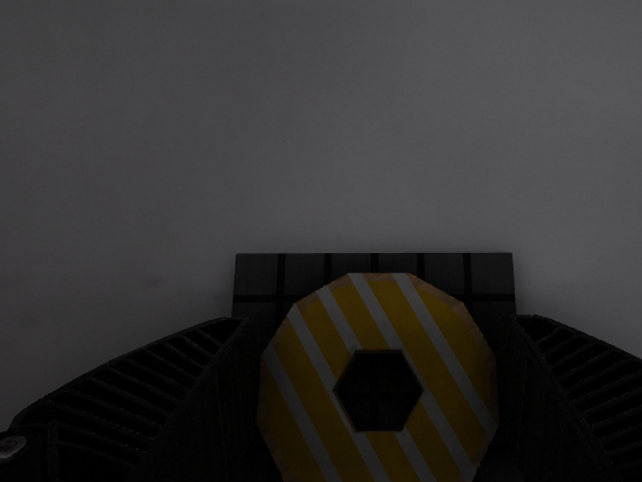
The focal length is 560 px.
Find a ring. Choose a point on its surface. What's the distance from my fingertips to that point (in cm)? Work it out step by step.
Where the fingertips would meet: at (378, 355), depth ≈ 13.4 cm
Ring: at (455, 413), depth ≈ 12.5 cm
Ahead = object depth - fingertip depth = 12.5 - 13.4 = -0.9 cm
Right of the fingertips ≈ 1.7 cm
Down from the fingertips ≈ 1.1 cm
Total distance = √(ahead² + right² + down²) = √((-0.9)² + 1.7² + 1.1²) = 2.2 cm
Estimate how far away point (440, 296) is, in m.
0.132
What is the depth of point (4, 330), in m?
0.144
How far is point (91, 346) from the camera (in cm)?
14.3
